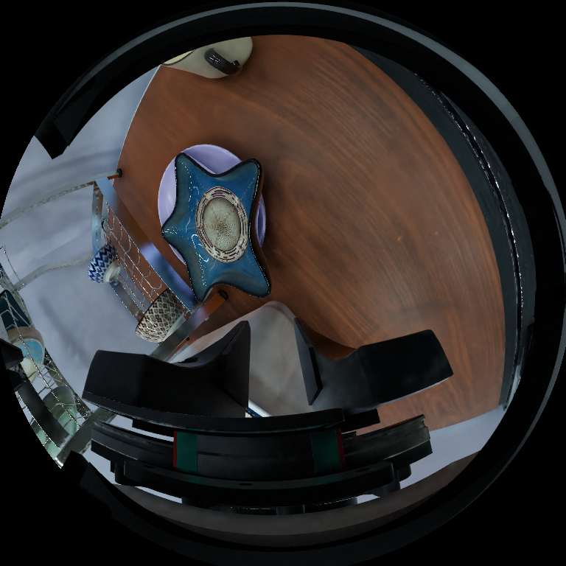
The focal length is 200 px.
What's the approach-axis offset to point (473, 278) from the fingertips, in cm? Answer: 2.3cm
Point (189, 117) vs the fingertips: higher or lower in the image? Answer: Higher
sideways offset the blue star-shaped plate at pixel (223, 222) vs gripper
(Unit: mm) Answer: Left by 57mm
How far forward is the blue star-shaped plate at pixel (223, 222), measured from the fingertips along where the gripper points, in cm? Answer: 15.4cm
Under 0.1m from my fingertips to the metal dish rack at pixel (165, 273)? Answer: No
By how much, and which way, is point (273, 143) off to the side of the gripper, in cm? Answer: Right by 1.2cm
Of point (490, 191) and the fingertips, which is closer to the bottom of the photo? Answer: The fingertips
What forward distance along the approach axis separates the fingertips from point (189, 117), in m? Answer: 0.242m
